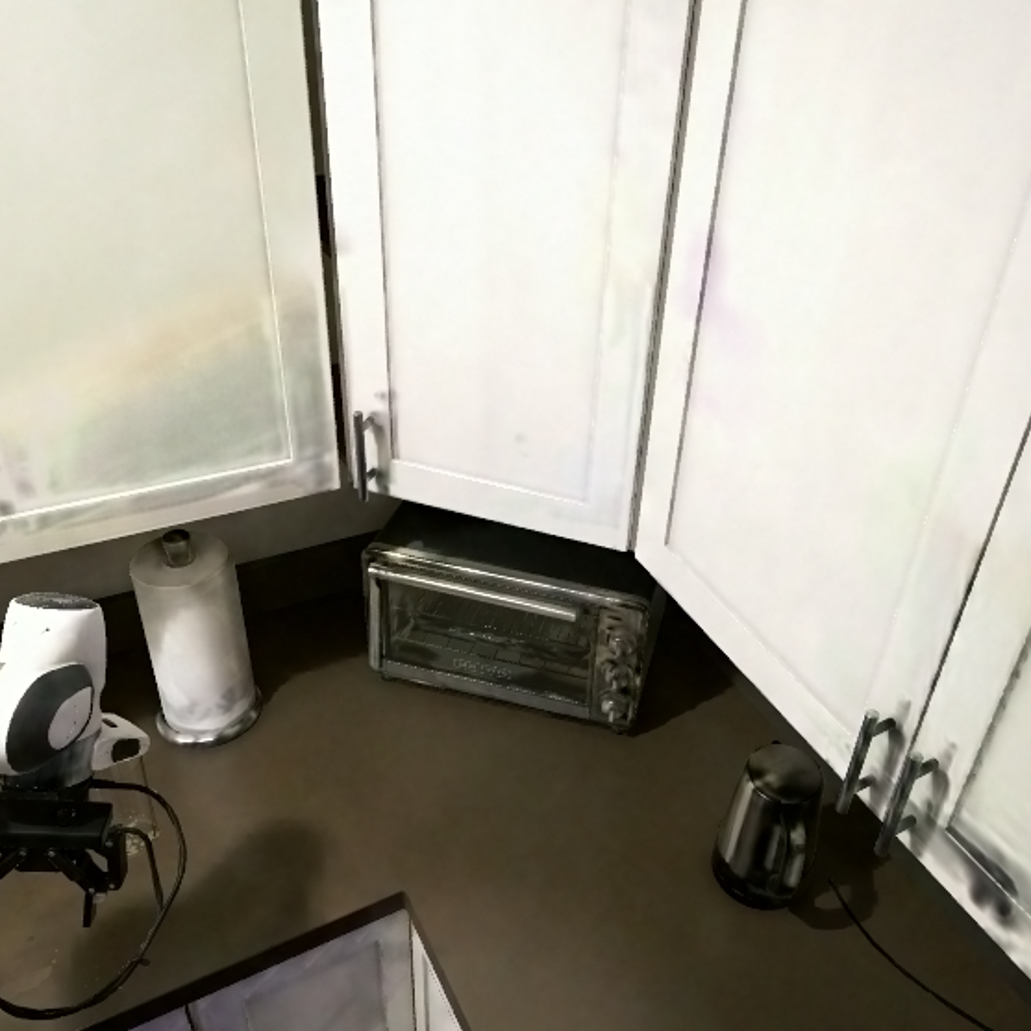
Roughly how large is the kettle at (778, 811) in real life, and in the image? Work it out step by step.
True size ≈ 18.5 cm
Edges: (751, 880), (803, 751)
Apparent size = √((803 - 751)² + (880 - 751)²) = 139 px
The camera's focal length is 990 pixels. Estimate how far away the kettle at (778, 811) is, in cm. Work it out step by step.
Depth = focal length × true size / apparent size = 990 × 18.5 / 139 = 131.8 cm
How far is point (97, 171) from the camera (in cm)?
96.8
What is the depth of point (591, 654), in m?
1.49
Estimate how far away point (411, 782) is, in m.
1.46
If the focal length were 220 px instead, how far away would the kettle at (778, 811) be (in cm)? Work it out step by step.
Depth = focal length × true size / apparent size = 220 × 18.5 / 139 = 29.3 cm
